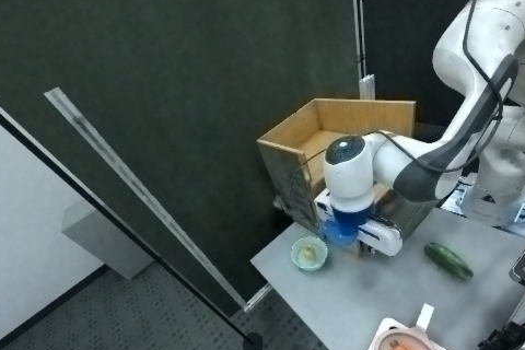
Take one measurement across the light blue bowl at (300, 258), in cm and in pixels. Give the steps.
Real span ≈ 12.6 cm
Edge pixels: (291, 253), (326, 253)
Apparent span = 326 − 291 = 35 px
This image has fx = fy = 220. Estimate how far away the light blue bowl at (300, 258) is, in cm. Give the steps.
Distance from the camera = focal length × real span ÷ apparent span = 220 × 12.6 ÷ 35 = 79.2 cm
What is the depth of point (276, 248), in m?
0.917
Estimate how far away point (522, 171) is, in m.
0.645
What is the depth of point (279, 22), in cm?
77.0
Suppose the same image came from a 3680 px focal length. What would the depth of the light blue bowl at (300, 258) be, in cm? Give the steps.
Distance from the camera = focal length × real span ÷ apparent span = 3680 × 12.6 ÷ 35 = 1324.8 cm
